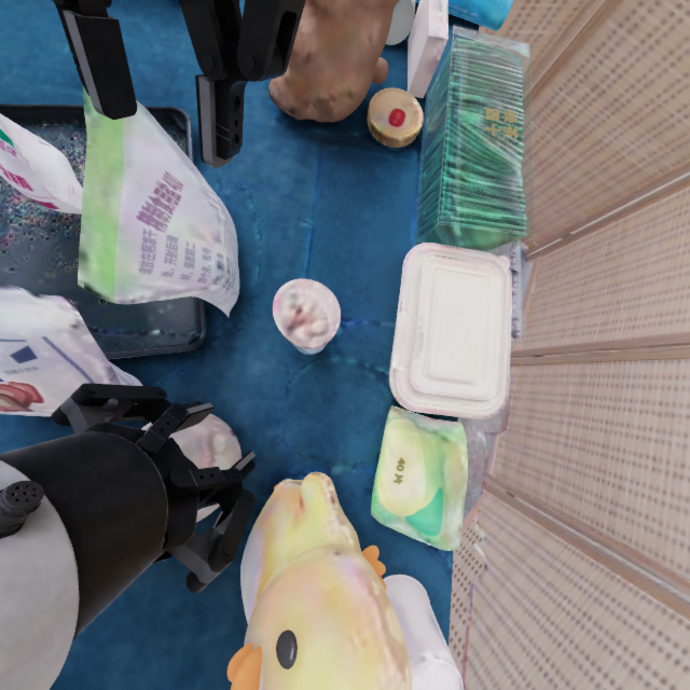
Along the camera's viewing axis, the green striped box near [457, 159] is 11.8 inches out.
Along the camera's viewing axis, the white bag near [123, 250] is 7.8 inches out.
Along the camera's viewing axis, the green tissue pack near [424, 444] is 11.8 inches out.
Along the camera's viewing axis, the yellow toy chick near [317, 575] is 6.9 inches out.
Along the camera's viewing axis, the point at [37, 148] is 10.1 inches out.
